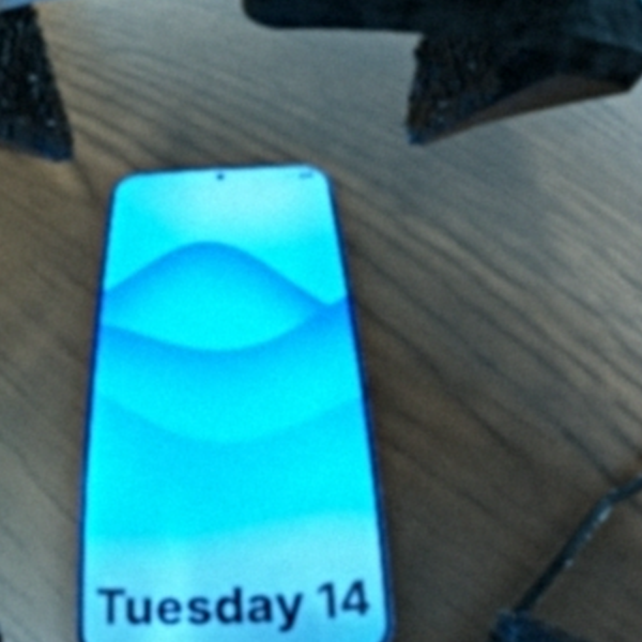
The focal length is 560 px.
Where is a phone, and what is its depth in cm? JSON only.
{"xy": [239, 575], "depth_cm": 12.9}
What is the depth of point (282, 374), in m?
0.15
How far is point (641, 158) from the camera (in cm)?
20.7
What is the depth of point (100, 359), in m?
0.15
